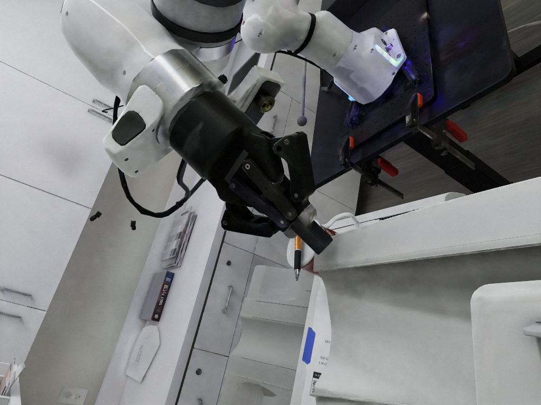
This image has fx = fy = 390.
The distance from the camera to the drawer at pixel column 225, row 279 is 167 cm.
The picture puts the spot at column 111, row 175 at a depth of 210 cm.
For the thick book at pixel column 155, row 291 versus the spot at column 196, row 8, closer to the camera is the spot at column 196, row 8.
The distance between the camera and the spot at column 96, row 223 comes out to 200 cm.
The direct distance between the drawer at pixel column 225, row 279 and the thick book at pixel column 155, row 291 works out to 48 cm.
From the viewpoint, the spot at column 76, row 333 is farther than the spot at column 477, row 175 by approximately 74 cm.
